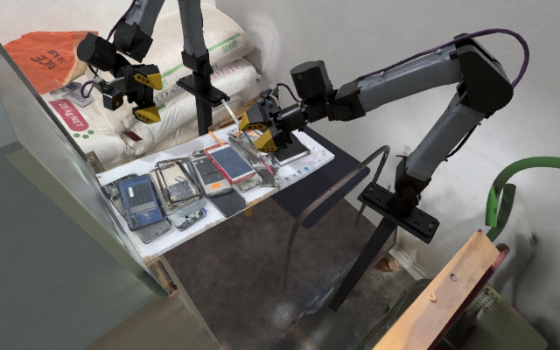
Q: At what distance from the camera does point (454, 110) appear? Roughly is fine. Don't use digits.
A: Fifty-six centimetres.
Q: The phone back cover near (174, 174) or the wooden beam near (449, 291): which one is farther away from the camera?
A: The phone back cover.
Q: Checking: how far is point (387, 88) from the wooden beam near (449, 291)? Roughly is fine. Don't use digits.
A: Forty-six centimetres.
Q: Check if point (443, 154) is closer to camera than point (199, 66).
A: Yes.
